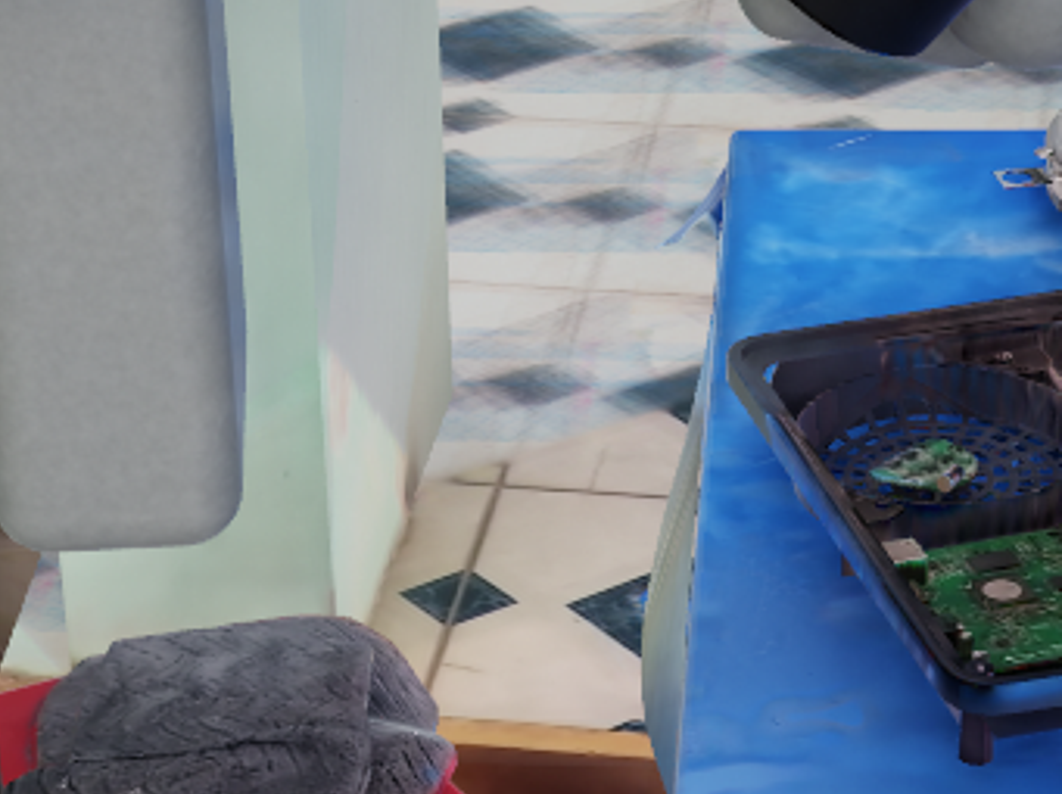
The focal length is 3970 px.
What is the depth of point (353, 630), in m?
2.250
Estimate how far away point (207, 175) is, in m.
1.393
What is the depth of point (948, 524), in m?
1.576
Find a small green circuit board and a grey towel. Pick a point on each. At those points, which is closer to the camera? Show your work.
Small green circuit board: pixel (929, 468), depth: about 162.8 cm
Grey towel: pixel (232, 789), depth: about 206.5 cm
Compare the depths: 162.8 < 206.5
Closer to the camera: small green circuit board
